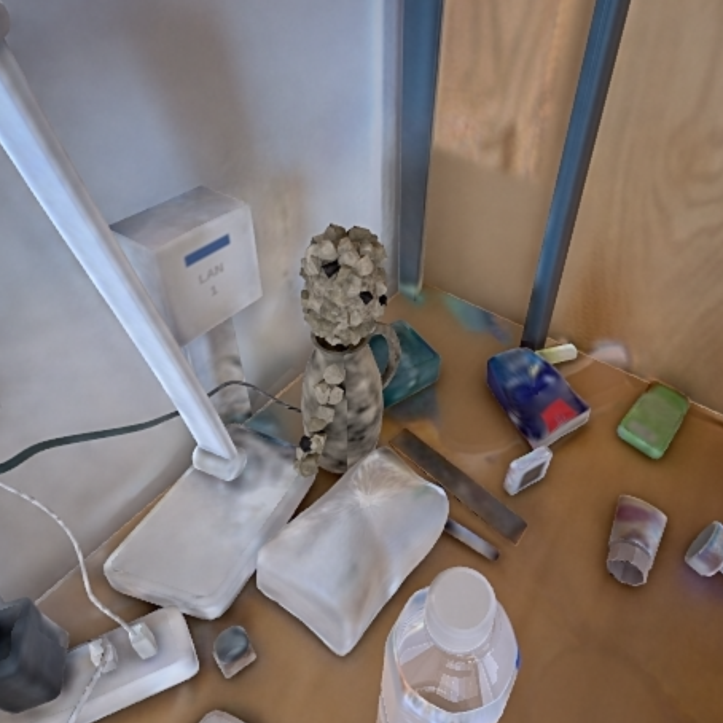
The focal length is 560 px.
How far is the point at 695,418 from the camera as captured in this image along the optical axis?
560 millimetres

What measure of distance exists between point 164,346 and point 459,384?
0.328 m

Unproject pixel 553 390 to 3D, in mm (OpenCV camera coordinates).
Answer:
(201, 30, 562)

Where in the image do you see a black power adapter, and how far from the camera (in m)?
[13, 637], 0.352 m

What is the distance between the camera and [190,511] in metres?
0.470

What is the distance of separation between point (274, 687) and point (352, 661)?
0.053 metres

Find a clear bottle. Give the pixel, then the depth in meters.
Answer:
[440,695], 0.245 meters

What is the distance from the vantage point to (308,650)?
424 millimetres

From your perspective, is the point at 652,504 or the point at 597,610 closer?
the point at 597,610

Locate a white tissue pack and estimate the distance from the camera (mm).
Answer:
[355, 558], 406 mm

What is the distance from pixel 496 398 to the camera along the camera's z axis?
58.4 cm

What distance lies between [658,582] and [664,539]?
0.136 feet

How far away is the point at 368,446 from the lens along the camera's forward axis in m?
0.498

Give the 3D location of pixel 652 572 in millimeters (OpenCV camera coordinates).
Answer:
(242, 174, 449)

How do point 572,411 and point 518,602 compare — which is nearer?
point 518,602

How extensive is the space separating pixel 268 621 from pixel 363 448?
14.3 centimetres

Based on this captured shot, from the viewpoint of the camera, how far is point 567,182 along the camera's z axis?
0.475m

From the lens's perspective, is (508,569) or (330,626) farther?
(508,569)

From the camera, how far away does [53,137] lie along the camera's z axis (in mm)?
254

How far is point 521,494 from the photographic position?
1.653 feet

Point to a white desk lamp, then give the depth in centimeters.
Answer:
(230, 526), 46.1 centimeters
